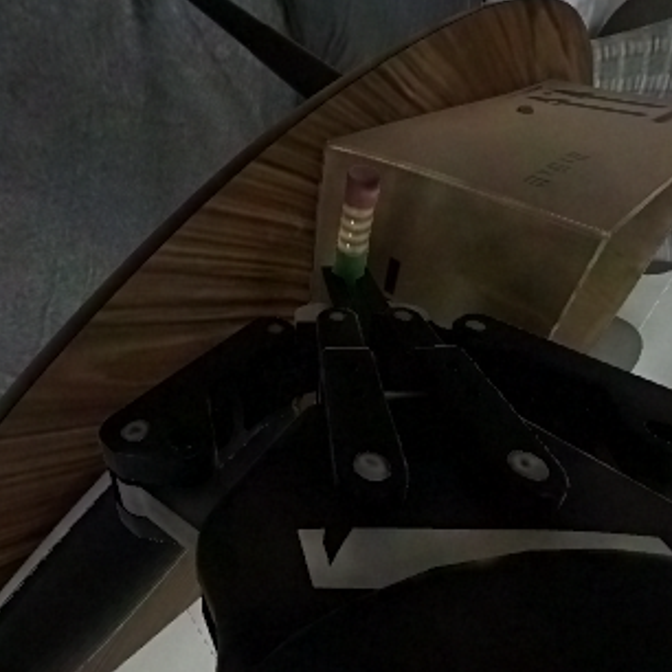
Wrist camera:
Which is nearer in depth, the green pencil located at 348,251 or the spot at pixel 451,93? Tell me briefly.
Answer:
Going with the green pencil located at 348,251.
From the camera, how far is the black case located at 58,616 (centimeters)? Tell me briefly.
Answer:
Roughly 15.5 cm from the viewpoint.
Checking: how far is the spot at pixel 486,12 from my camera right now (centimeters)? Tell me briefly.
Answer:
Roughly 21.7 cm from the viewpoint.
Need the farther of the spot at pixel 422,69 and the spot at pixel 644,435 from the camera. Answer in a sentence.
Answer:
The more distant is the spot at pixel 422,69.
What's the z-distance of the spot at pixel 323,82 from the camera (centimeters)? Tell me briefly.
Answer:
29.4 cm.
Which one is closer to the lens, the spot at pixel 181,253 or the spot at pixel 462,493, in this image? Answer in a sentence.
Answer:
It's the spot at pixel 462,493.
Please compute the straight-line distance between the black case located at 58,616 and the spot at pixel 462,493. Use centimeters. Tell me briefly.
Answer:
17.1 cm
